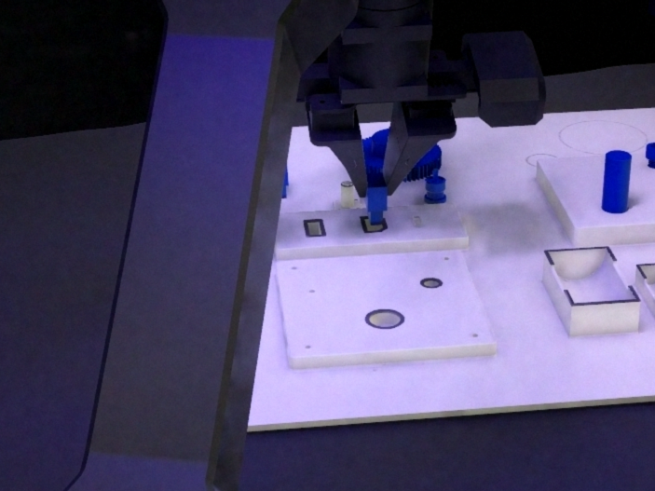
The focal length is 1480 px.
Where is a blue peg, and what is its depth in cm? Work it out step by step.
Pixel: (619, 160)
Endpoints: (614, 213), (619, 150)
Size in the image = sqrt((619 - 614)^2 + (213 - 150)^2) = 63 px
True size ≈ 3.9 cm
Depth = focal length * true size / size in the image = 1480 * 3.9 / 63 = 91.6 cm
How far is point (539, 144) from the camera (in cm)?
104.7
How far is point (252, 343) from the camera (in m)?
0.449
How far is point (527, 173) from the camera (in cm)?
100.4
